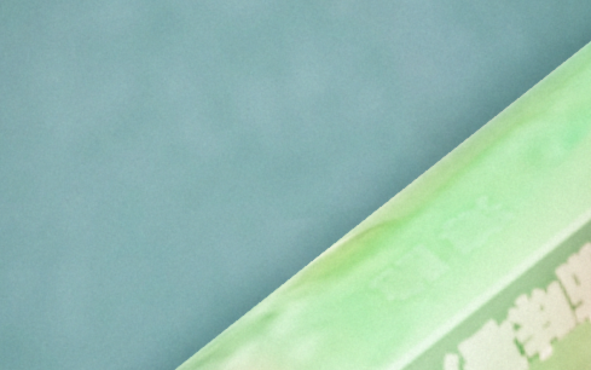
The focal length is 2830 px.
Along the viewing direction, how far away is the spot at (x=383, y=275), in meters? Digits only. 0.524
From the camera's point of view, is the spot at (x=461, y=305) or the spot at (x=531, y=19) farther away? spot at (x=531, y=19)
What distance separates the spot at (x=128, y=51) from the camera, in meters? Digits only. 0.595
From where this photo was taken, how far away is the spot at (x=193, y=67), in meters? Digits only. 0.597
